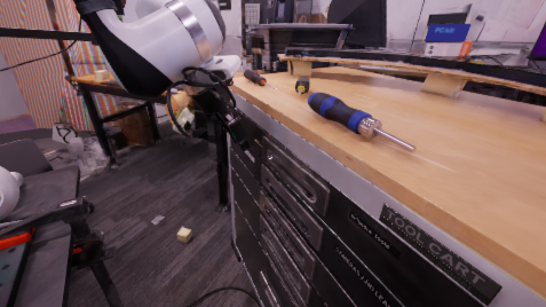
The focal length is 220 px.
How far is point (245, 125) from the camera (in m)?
0.569
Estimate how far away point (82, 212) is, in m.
0.320
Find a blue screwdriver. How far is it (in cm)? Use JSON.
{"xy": [333, 111], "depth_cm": 34.0}
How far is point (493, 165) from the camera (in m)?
0.247
